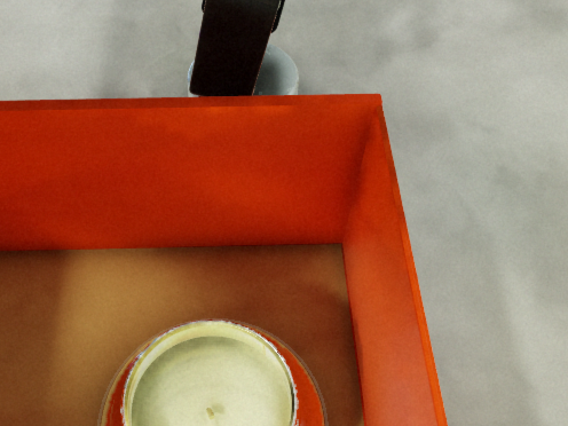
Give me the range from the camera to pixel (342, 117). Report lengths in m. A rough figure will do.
0.25 metres

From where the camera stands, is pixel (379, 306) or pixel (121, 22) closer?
Pixel (379, 306)

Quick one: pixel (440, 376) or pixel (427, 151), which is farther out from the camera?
Pixel (427, 151)

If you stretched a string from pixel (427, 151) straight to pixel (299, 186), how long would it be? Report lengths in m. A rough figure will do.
0.11 metres

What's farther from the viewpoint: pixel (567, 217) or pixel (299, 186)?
Pixel (567, 217)

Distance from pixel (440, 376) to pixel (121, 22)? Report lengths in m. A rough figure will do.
0.28 metres

